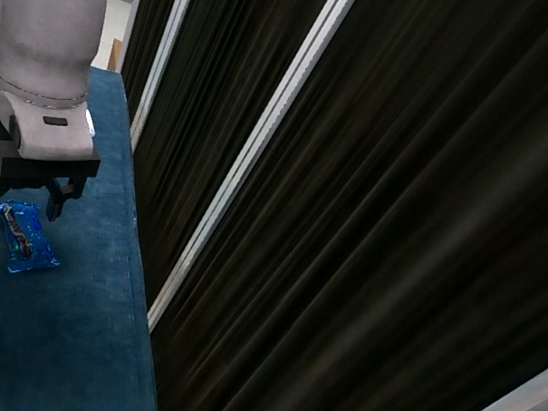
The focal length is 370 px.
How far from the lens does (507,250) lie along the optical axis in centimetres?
27.3

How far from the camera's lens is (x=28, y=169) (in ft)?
1.142

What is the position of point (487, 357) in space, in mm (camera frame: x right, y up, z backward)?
(152, -108, -272)

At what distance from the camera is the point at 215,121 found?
2.387ft

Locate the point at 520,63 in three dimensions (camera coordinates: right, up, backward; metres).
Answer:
(0.183, 0.105, -0.291)

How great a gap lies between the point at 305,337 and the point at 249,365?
132 mm

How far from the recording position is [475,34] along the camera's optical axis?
1.074 ft

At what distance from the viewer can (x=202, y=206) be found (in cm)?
73.5

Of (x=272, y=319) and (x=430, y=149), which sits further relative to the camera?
(x=272, y=319)

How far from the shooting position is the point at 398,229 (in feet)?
1.163

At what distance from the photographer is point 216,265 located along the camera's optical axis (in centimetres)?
64.6

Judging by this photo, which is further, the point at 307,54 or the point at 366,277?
the point at 307,54

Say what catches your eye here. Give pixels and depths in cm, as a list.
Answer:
- blue snack packet (26, 239): 46.8 cm

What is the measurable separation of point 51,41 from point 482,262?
1.302 ft

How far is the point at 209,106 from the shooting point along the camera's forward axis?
748mm

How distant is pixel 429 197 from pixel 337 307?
0.497 ft

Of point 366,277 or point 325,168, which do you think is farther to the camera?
point 325,168

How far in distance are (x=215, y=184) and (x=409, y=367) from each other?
1.583 feet
